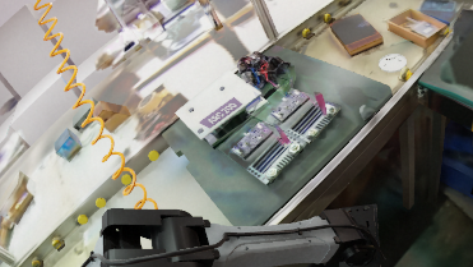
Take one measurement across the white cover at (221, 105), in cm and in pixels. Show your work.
Real size ≈ 23.9 cm
Edge pixels: (193, 132), (247, 83)
Size in pixels = sqrt((247 - 193)^2 + (132 - 83)^2) = 73 px
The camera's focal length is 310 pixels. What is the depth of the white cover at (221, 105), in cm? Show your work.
Distance from the camera = focal length * real size / size in pixels = 310 * 23.9 / 73 = 101.5 cm
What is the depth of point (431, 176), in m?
1.165
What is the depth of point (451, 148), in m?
1.151
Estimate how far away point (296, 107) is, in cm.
88.4
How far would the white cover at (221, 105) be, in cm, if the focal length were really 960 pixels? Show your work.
Distance from the camera = focal length * real size / size in pixels = 960 * 23.9 / 73 = 314.3 cm
